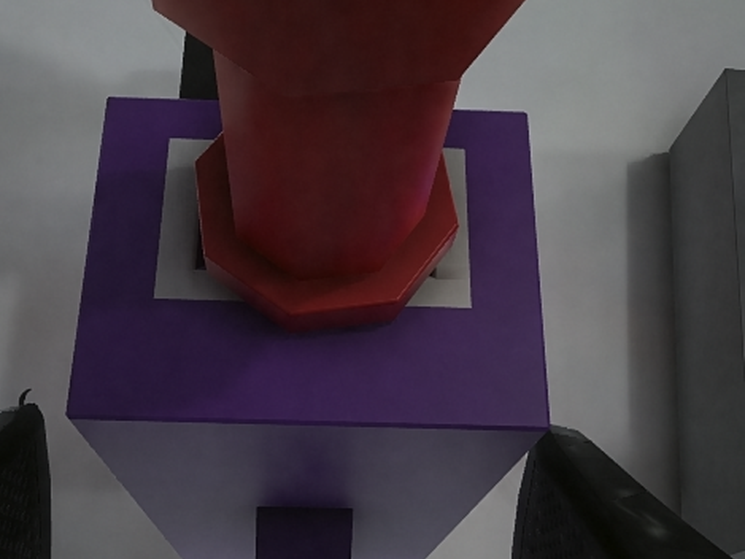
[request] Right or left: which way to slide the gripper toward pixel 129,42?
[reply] left
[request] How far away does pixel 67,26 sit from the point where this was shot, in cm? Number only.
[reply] 32.1
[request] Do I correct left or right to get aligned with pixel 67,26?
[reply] left
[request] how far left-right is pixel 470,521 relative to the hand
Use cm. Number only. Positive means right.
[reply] 4.4
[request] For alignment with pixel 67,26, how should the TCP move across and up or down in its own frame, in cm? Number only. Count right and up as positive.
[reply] -8.0, 2.6
